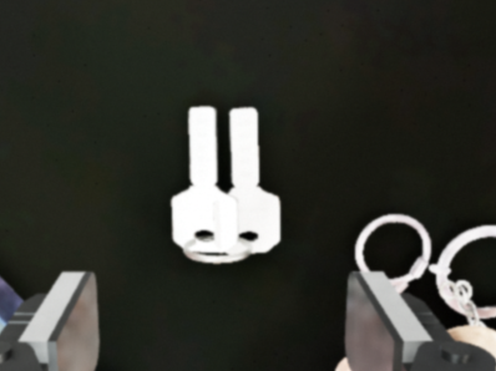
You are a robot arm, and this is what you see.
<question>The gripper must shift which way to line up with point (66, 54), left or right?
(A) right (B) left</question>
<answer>B</answer>
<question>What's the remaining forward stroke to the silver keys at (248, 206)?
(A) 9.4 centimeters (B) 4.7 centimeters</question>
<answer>B</answer>
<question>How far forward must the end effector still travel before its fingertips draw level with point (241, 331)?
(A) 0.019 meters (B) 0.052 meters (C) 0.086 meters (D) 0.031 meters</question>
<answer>B</answer>
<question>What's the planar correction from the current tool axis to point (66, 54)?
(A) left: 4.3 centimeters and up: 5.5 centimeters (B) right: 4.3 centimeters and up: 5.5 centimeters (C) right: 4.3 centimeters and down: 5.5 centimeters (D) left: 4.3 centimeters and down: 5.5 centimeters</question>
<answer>A</answer>
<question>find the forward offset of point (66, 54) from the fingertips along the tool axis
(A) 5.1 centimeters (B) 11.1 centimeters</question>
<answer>A</answer>
